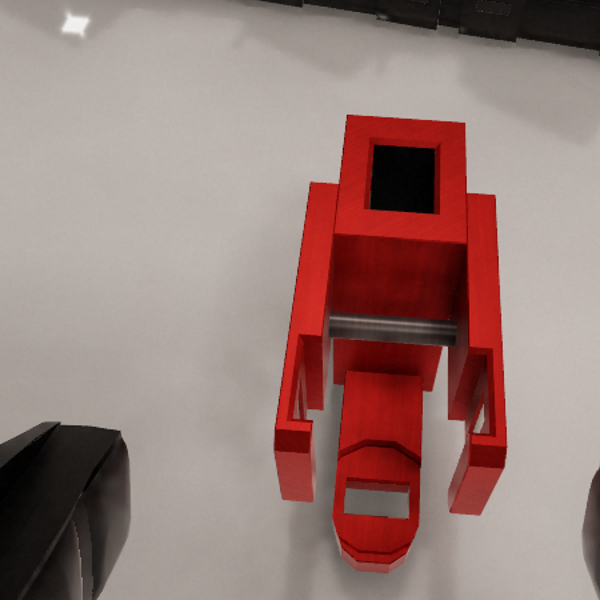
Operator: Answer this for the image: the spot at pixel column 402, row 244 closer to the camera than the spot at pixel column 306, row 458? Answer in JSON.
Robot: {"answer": false}
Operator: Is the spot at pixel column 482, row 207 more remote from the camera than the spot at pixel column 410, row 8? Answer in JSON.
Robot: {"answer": false}
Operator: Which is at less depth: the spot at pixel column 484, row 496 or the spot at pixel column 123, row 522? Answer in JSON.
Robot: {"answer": "spot at pixel column 123, row 522"}
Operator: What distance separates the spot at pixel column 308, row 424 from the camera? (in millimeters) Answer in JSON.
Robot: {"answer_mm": 135}
